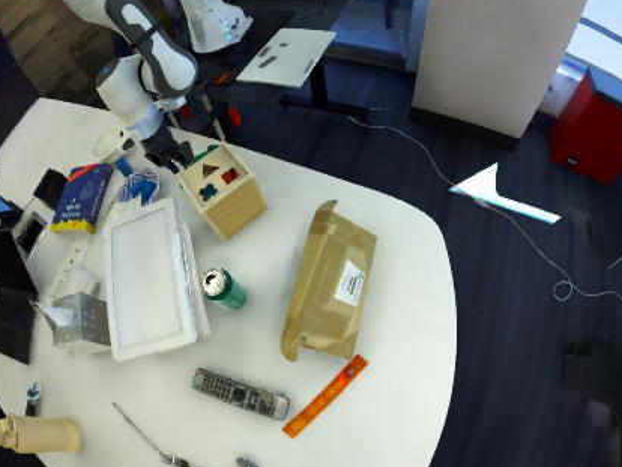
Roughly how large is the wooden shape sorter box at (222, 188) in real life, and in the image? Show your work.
Actual span ~ 19.0 cm
Edge pixels: (200, 159), (249, 223)
Span in the image = sqrt((249 - 200)**2 + (223 - 159)**2) = 81 px
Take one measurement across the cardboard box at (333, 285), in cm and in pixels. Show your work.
Actual span ~ 13.6 cm
Edge pixels: (297, 276), (365, 293)
Span in the image = sqrt((365 - 297)**2 + (293 - 276)**2) = 70 px
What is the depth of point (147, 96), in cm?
57.1
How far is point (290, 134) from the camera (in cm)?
189.1
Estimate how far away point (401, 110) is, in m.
1.94
